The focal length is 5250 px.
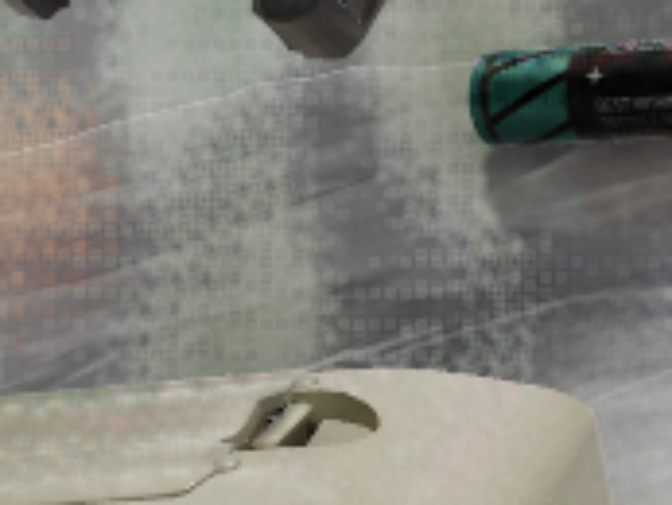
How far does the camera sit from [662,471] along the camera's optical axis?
17.67 inches

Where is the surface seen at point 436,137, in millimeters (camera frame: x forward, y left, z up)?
(562, -11, 12)

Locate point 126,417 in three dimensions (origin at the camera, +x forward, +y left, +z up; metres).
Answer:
(0.417, 0.017, -0.013)

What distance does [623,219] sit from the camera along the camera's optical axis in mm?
520

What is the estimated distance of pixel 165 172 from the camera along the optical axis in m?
0.572

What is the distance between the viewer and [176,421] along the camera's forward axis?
0.415 metres

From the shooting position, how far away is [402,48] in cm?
60.2

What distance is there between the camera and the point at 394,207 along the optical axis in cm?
54.1

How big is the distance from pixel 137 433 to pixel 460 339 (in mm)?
85

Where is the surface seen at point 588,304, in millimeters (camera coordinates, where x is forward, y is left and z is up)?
(496, -24, -5)

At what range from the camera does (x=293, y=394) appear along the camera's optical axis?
1.360 ft

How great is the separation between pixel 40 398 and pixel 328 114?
158 millimetres

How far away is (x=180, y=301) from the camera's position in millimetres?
525

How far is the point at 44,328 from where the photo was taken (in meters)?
0.526
